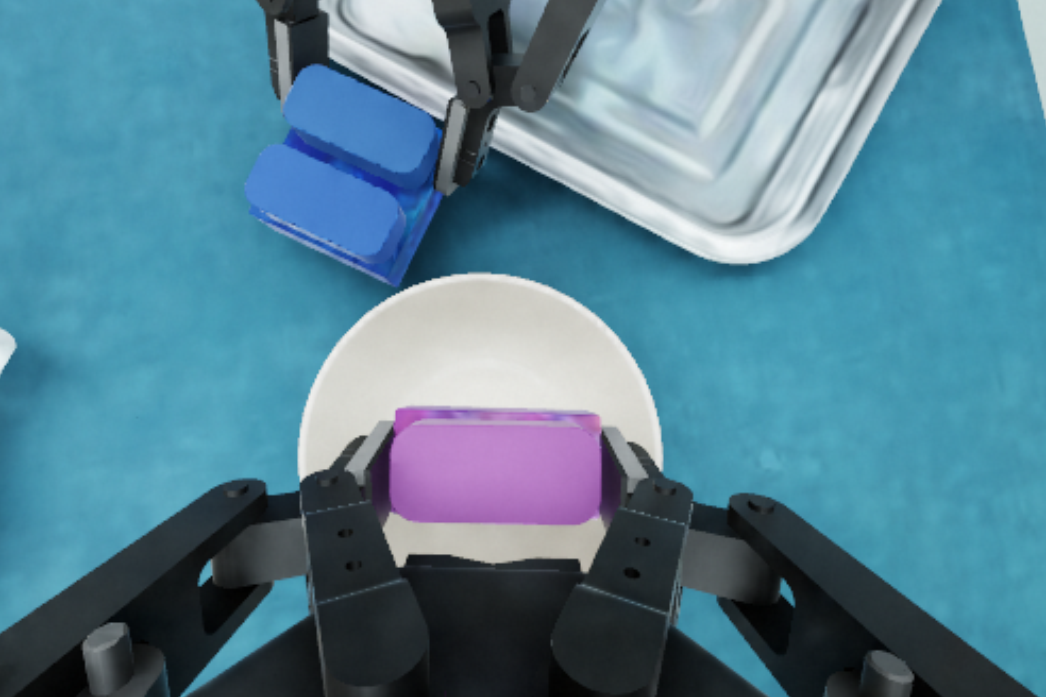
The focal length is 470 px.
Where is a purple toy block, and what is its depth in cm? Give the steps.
Position in the image: (502, 483)
Endpoints: (389, 465), (601, 465)
Size in the image = 601 - 389 = 212 px
True size: about 5.6 cm
Distance = focal length * true size / size in the image = 470 * 5.6 / 212 = 12.4 cm
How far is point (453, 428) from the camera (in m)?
0.126
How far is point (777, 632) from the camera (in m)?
0.092
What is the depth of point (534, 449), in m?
0.125
